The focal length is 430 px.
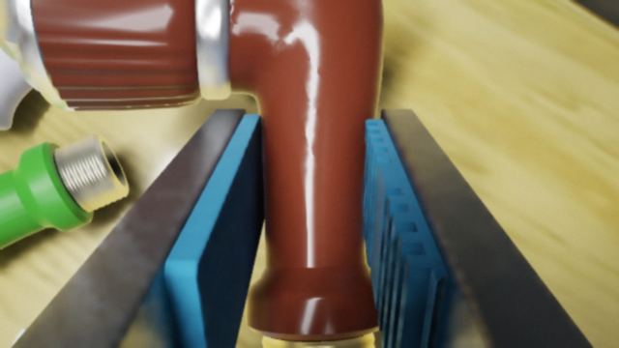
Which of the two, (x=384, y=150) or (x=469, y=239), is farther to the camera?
(x=384, y=150)

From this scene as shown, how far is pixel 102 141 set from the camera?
0.125 m

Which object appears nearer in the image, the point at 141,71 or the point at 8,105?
the point at 141,71

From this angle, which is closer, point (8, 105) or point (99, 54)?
point (99, 54)

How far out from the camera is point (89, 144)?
11.9cm

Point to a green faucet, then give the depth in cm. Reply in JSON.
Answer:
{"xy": [44, 192], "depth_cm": 11.2}

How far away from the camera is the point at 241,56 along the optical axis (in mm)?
75

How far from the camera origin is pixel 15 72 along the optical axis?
0.410ft

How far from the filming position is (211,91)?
0.080m

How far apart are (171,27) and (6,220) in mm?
82

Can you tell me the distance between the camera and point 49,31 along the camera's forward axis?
0.213 ft

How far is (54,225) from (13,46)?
6.4 centimetres

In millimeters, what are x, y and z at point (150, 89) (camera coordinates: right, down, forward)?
(-28, -15, 75)

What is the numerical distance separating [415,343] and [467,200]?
0.054 ft

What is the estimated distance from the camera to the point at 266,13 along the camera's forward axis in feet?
0.240

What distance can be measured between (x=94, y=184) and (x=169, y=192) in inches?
3.19

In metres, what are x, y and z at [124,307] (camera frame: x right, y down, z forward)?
(-0.014, 0.010, 0.033)

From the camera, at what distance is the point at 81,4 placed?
0.064 metres
